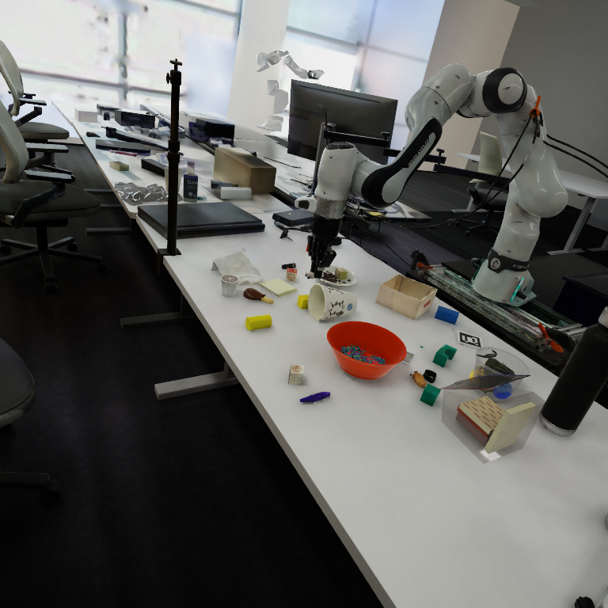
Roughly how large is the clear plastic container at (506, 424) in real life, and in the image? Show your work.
Real size ~ 17.1 cm
Edge pixels: (449, 430), (538, 395)
Apparent size = sqrt((538 - 449)**2 + (430 - 395)**2) = 96 px
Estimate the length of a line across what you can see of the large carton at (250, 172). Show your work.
Real size ~ 33.7 cm
Edge pixels: (214, 158), (274, 182)
Apparent size = sqrt((274 - 214)**2 + (182 - 158)**2) = 65 px
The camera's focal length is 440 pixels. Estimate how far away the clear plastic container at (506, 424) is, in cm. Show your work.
Depth = focal length * real size / apparent size = 440 * 17.1 / 96 = 78.4 cm
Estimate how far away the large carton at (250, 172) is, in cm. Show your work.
Depth = focal length * real size / apparent size = 440 * 33.7 / 65 = 228.1 cm
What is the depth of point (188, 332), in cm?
227.8
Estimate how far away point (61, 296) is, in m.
2.365
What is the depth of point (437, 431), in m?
0.849
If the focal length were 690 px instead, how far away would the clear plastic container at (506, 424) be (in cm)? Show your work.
Depth = focal length * real size / apparent size = 690 * 17.1 / 96 = 122.9 cm
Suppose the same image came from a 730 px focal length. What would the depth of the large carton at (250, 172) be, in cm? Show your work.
Depth = focal length * real size / apparent size = 730 * 33.7 / 65 = 378.5 cm
